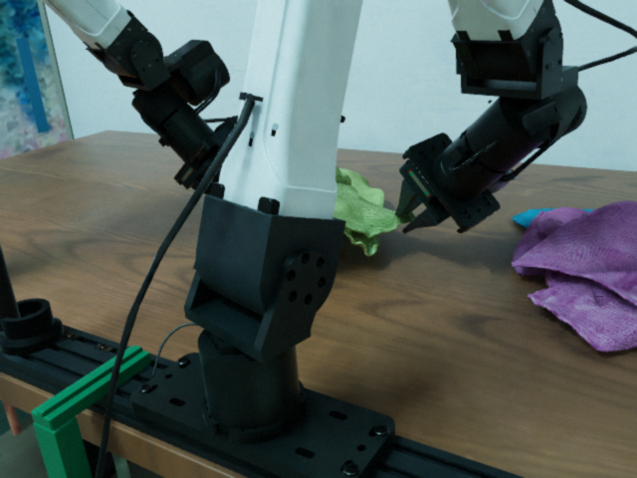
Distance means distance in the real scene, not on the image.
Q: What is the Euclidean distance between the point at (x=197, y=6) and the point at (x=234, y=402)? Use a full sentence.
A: The real-world distance between the point at (x=197, y=6) and the point at (x=234, y=402) is approximately 1.102 m.
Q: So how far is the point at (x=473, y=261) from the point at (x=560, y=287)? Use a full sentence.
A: distance from the point at (x=473, y=261) to the point at (x=560, y=287) is roughly 0.123 m
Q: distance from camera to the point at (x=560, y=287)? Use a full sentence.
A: Along the camera's viewing axis, the point at (x=560, y=287) is 0.572 m out.
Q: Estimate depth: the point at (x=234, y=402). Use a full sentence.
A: From where the picture was taken, the point at (x=234, y=402) is about 0.379 m away.
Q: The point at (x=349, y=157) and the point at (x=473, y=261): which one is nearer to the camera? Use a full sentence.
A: When the point at (x=349, y=157) and the point at (x=473, y=261) are compared by distance to the camera, the closer is the point at (x=473, y=261).
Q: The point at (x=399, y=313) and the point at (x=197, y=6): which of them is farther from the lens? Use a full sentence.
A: Out of the point at (x=399, y=313) and the point at (x=197, y=6), the one further from the camera is the point at (x=197, y=6).
